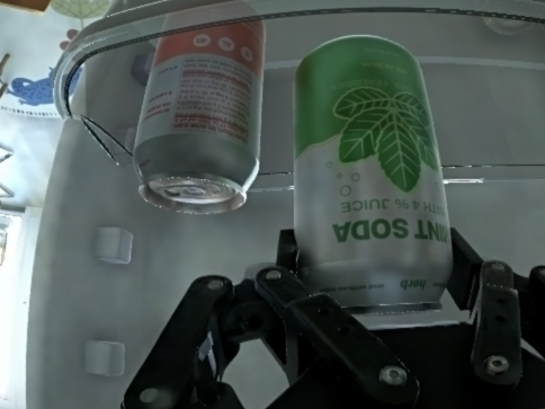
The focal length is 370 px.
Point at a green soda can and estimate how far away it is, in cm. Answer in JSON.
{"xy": [346, 246], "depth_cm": 12.3}
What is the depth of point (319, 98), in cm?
14.5
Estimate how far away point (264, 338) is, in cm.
11.9
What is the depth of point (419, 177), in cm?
12.9
